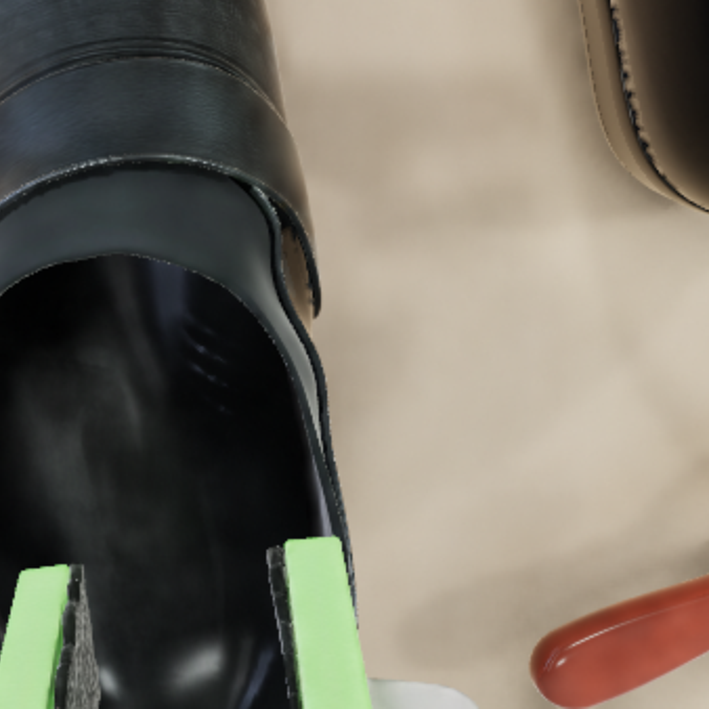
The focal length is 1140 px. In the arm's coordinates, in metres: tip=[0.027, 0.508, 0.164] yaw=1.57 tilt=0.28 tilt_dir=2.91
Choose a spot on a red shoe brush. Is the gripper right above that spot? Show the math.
Red shoe brush: pixel (582, 645)
Spot straight below the gripper: (172, 462)
Offset right in the image ≈ 0.086 m
Offset up in the image ≈ -0.053 m
Image right, in the arm's axes = (cos(yaw), sin(yaw)) = (cos(1.57), sin(1.57)) = (0.001, 1.000)
Image up, in the arm's axes = (-sin(yaw), cos(yaw)) = (-1.000, 0.001)
Move = offset right × image right + offset up × image up = 0.086 × (0.001, 1.000) + (-0.053) × (-1.000, 0.001) = (0.053, 0.086) m
New position = tip + move = (0.027, 0.508) + (0.053, 0.086) = (0.080, 0.594) m
Distance to move = √(0.053² + 0.086²) = 0.101 m
Lined up (within 0.02 m)? 0.101 ≥ 0.02, so no
